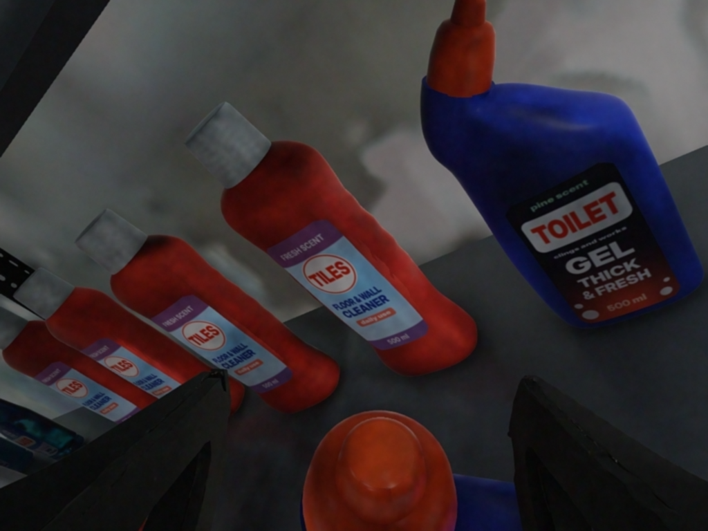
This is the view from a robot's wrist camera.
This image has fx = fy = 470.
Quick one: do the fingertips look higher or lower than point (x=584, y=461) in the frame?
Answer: Higher.
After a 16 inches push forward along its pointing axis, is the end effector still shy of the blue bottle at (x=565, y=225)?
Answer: No.
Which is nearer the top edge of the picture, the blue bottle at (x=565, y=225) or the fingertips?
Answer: The blue bottle at (x=565, y=225).
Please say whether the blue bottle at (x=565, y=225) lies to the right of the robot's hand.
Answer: Yes.
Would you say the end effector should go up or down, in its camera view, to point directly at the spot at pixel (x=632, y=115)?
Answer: Up.
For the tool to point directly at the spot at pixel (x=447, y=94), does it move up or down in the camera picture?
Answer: Up.
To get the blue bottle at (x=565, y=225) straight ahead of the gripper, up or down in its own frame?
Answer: Down.
